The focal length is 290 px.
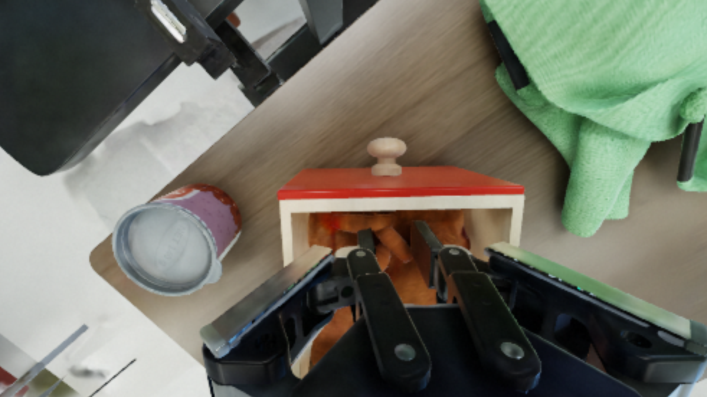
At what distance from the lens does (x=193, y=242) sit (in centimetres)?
18.1

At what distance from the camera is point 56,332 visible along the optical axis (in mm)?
1098

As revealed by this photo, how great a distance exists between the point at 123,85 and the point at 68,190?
1.137 metres

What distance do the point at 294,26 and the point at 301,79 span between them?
750 millimetres

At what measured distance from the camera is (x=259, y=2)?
787 mm

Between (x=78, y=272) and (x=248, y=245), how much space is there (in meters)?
1.264

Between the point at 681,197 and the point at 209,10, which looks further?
the point at 681,197

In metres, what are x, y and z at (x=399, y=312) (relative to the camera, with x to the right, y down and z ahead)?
(0.012, 0.032, 0.083)

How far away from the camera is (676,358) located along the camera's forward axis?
0.076 m

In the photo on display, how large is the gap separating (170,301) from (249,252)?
0.301ft

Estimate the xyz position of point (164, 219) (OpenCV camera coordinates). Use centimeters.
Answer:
(-12.2, 1.3, 17.5)

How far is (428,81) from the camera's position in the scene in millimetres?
203

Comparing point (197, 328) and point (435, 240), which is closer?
point (435, 240)

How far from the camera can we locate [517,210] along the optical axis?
138 millimetres

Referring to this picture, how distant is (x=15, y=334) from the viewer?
1.095 metres

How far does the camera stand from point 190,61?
0.129m

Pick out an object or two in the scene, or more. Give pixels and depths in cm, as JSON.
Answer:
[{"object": "purple can", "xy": [219, 217], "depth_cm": 19.2}, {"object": "green towel", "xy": [621, 25], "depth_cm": 15.8}]

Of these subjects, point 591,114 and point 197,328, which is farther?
point 197,328
